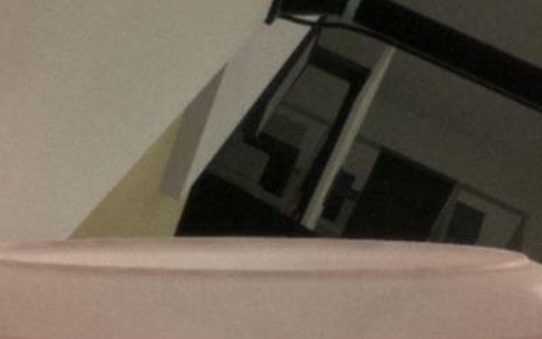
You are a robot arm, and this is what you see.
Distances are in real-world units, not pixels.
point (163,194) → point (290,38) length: 12.0 inches
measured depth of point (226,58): 29.3 inches
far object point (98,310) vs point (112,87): point (112,87)
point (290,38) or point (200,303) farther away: point (290,38)
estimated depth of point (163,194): 43.4 inches
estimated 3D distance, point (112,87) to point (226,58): 9.9 inches
